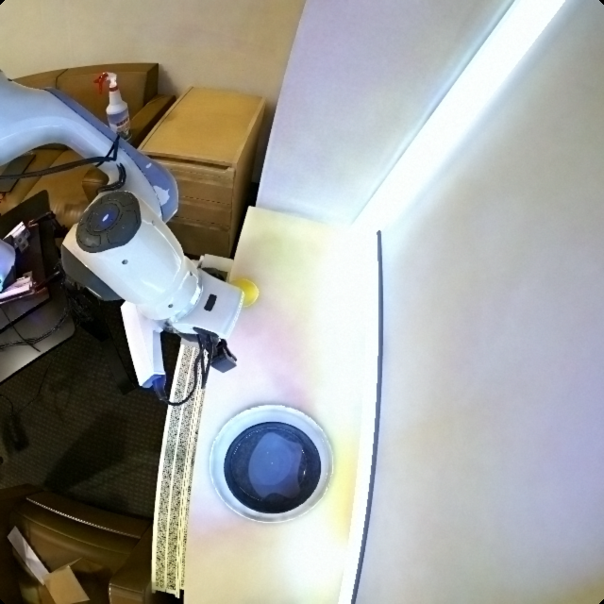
[request] The spot at [483, 148] and the spray bottle at [116, 125]: which one is nearer to the camera?
[reply] the spot at [483, 148]
[request] The dark blue bowl at [278, 466] and the spot at [92, 417]: which one is nearer to the camera?
[reply] the dark blue bowl at [278, 466]
[request] The spot at [466, 192] and the spot at [102, 290]: which one is nearer to the camera?
[reply] the spot at [102, 290]
[request] The spot at [323, 126] and the spot at [80, 472]: which one is nearer to the camera?
[reply] the spot at [323, 126]
[request] Please determine how far apart the dark blue bowl at [278, 466] and the spray bottle at [116, 125] are.
[reply] 1234 millimeters
[request] the depth at the spot at [532, 84]?
[reply] 269 millimeters
